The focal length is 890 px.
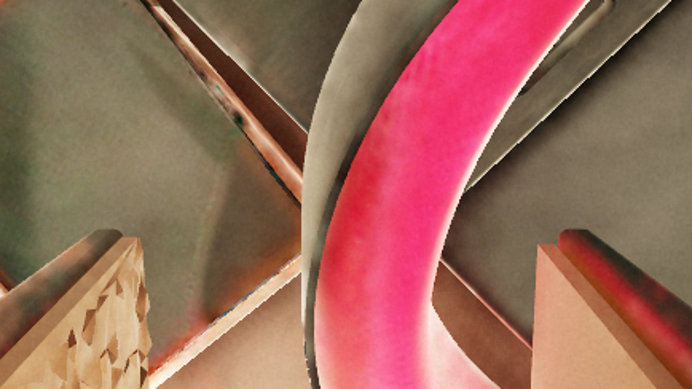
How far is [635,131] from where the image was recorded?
0.149 m

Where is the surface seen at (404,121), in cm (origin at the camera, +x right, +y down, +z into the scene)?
(0.6, -0.7, 8.9)

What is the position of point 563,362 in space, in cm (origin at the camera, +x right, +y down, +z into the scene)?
(2.3, 1.8, 9.3)

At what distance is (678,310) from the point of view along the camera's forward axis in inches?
3.04

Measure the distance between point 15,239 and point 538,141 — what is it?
0.326ft

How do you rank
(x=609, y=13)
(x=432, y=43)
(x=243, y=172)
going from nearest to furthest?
(x=432, y=43) → (x=609, y=13) → (x=243, y=172)

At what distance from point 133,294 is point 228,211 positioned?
2.57 inches

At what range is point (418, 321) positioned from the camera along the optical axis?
0.102 meters

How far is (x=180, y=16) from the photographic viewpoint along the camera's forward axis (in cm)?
17.4

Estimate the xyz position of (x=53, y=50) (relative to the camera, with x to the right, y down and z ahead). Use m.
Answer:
(-0.054, -0.027, 0.164)

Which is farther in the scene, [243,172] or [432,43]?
[243,172]

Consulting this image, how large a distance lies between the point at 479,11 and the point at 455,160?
0.050 ft

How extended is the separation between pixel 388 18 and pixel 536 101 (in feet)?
0.181

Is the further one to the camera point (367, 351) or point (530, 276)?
point (530, 276)

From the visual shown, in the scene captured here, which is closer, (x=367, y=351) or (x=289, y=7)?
(x=367, y=351)

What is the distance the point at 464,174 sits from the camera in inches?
3.67

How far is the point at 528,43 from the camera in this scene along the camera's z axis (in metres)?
0.086

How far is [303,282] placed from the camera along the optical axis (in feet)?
0.348

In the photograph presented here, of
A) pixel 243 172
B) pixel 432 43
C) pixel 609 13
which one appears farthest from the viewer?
pixel 243 172

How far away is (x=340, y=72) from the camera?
4.20 inches

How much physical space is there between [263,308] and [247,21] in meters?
0.064

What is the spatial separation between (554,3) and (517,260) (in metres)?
0.077

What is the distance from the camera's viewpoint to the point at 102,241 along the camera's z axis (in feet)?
0.330
